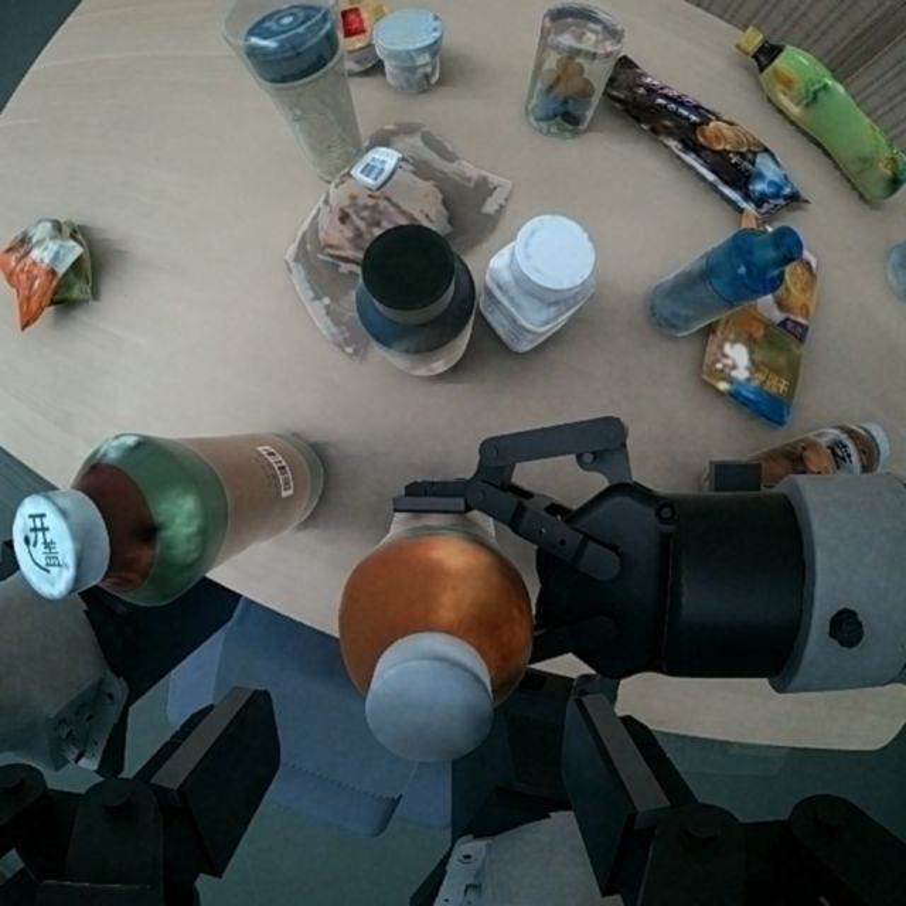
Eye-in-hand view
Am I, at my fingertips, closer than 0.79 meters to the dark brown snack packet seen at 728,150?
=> yes
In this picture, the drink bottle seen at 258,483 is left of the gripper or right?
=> Left, no doubt.
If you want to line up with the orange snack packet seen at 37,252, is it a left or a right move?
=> Left, I think.
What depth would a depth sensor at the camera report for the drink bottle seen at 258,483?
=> That's 0.205 meters.
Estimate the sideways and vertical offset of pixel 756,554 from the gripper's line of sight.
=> Move 0.108 meters right and 0.023 meters up.
